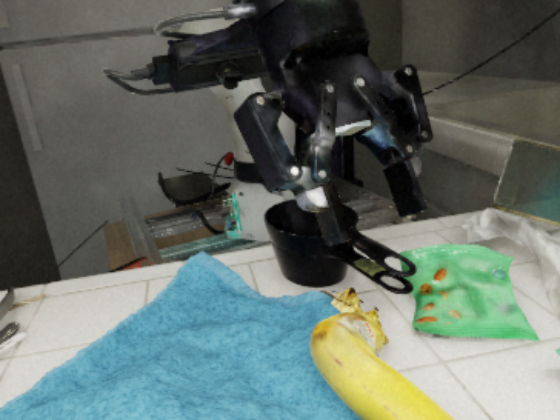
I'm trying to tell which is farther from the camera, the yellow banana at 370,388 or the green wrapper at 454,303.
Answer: The green wrapper is further away.
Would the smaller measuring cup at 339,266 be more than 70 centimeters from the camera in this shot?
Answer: no
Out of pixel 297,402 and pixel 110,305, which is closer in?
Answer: pixel 297,402
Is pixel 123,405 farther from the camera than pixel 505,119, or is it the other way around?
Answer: The farther one is pixel 505,119.
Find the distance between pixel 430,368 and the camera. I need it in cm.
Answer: Depth: 34.0 centimeters.
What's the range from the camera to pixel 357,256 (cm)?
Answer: Its depth is about 42.9 centimeters.
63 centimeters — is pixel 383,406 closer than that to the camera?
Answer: yes
